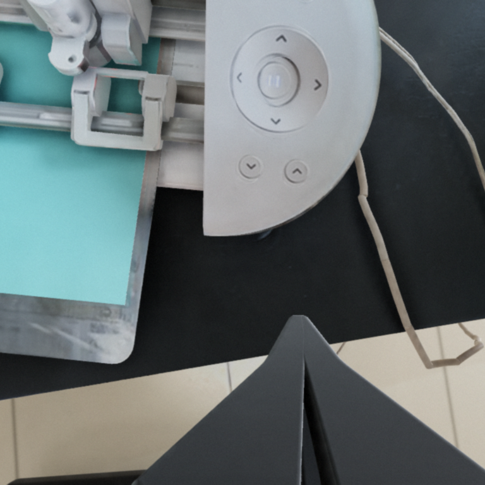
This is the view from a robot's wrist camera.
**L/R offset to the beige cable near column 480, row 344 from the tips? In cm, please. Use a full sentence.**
I need to move sideways to line up with the beige cable near column 480, row 344, and the move is 13.0 cm right.

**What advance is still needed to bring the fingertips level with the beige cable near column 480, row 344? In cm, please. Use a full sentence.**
Projected onto the approach axis, the distance from the fingertips to the beige cable near column 480, row 344 comes to 15.3 cm.

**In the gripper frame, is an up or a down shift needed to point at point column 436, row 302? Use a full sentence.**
In the gripper frame, the vertical direction toward point column 436, row 302 is down.

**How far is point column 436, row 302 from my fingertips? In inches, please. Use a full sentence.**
Measured at the fingertips, my distance to point column 436, row 302 is 6.2 in.

